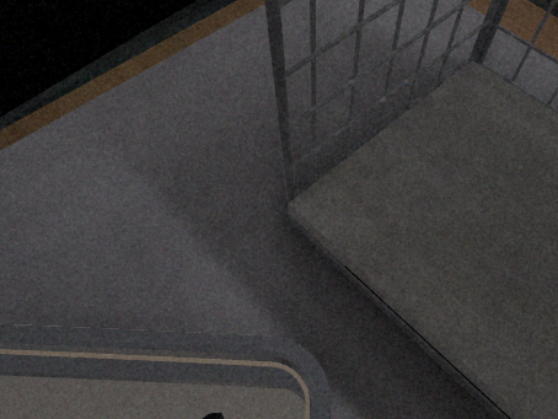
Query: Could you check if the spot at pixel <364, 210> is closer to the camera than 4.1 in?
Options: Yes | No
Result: No
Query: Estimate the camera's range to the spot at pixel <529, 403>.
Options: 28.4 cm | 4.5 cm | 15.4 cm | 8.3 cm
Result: 15.4 cm
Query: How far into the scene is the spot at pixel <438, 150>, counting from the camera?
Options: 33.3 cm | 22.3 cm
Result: 22.3 cm
